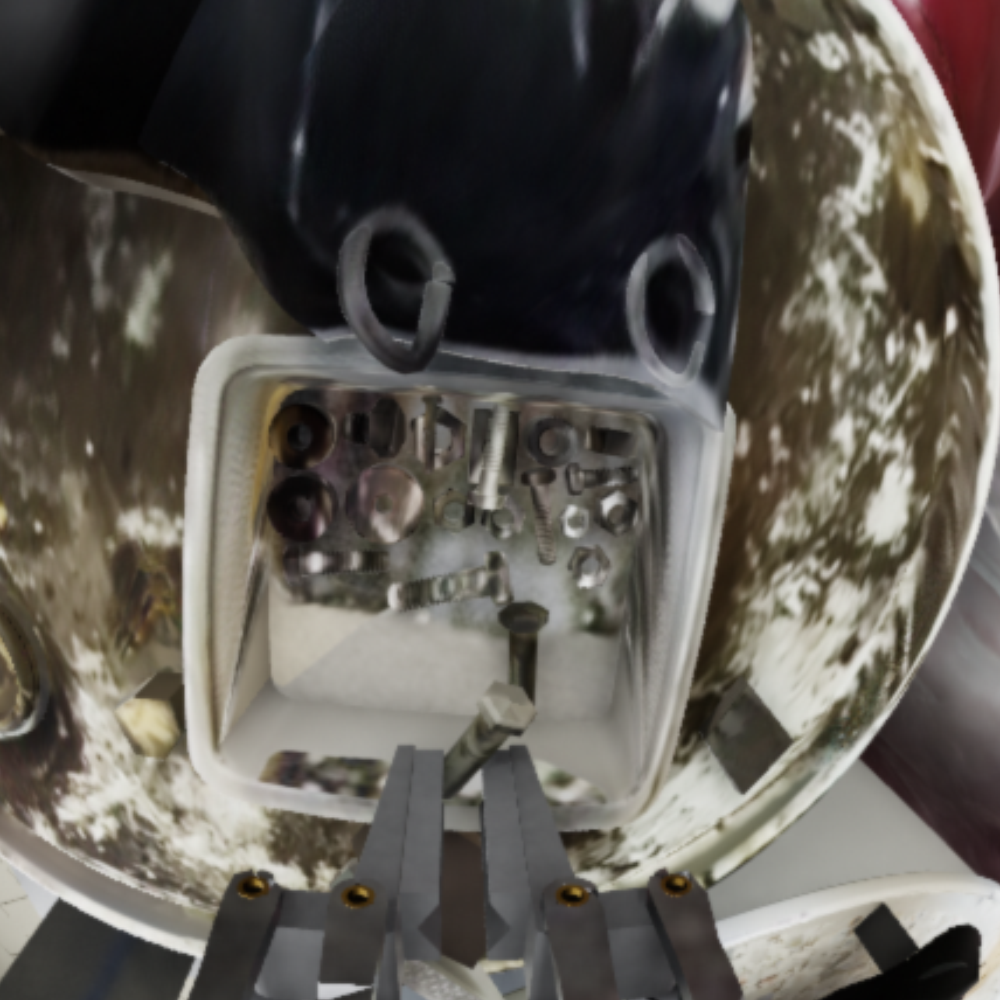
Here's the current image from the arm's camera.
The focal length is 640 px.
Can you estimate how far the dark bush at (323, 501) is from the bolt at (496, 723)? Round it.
Approx. 9 cm
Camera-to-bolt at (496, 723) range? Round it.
Approx. 14 cm
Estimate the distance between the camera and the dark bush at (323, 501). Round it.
Approx. 19 cm
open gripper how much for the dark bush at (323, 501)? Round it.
Approx. 2 cm
